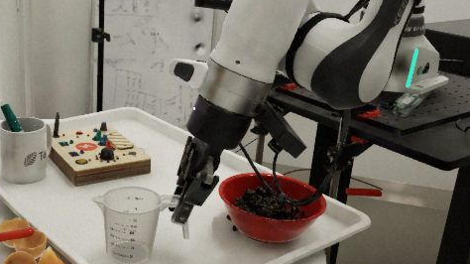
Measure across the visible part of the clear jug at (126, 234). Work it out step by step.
Real span ≈ 11.1 cm
Opposite edges: (120, 263), (138, 186)
Apparent span = √((138 − 120)² + (263 − 186)²) = 79 px
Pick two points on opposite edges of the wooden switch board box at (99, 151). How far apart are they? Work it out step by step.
Real span ≈ 15.8 cm
Opposite edges: (52, 161), (135, 145)
Apparent span = √((135 − 52)² + (161 − 145)²) = 85 px
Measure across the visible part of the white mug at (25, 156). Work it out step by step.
Real span ≈ 12.5 cm
Opposite edges: (25, 117), (25, 184)
Apparent span = 184 − 117 = 67 px
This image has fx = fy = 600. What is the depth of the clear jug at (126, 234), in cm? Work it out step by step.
Distance from the camera = focal length × real span ÷ apparent span = 600 × 11.1 ÷ 79 = 84.3 cm
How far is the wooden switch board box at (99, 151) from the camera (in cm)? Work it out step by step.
Distance from the camera = focal length × real span ÷ apparent span = 600 × 15.8 ÷ 85 = 111.5 cm
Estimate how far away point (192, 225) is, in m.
0.93
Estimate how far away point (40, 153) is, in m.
1.04
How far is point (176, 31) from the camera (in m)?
2.71
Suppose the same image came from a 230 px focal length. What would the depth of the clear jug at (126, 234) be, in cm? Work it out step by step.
Distance from the camera = focal length × real span ÷ apparent span = 230 × 11.1 ÷ 79 = 32.3 cm
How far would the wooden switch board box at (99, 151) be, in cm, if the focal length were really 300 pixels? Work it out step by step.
Distance from the camera = focal length × real span ÷ apparent span = 300 × 15.8 ÷ 85 = 55.8 cm
